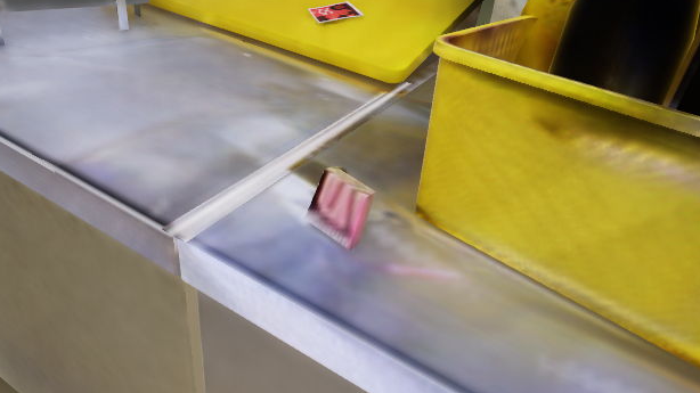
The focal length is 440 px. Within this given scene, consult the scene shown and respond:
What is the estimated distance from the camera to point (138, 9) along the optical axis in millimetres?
649

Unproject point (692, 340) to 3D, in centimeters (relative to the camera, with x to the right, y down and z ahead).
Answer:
(19.5, 8.2, 24.6)

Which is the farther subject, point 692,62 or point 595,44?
point 595,44

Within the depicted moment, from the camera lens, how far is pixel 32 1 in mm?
501

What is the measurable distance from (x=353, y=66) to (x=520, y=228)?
34.0cm

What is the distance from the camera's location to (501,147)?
0.26 meters

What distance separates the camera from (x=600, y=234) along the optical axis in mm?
251

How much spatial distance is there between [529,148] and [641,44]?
0.353 feet

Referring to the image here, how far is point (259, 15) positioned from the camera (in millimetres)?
618

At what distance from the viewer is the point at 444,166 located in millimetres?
297

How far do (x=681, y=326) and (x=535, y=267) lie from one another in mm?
83

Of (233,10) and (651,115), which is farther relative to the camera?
(233,10)

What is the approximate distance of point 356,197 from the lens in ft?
0.97

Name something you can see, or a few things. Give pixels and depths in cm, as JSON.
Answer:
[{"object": "red packet", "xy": [326, 10], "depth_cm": 61.4}, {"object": "small pink block", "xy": [348, 212], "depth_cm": 29.6}]

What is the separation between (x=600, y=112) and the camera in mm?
220

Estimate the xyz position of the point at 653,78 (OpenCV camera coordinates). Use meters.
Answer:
(0.199, -0.078, 0.284)

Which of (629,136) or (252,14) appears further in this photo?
(252,14)

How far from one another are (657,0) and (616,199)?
0.432 feet
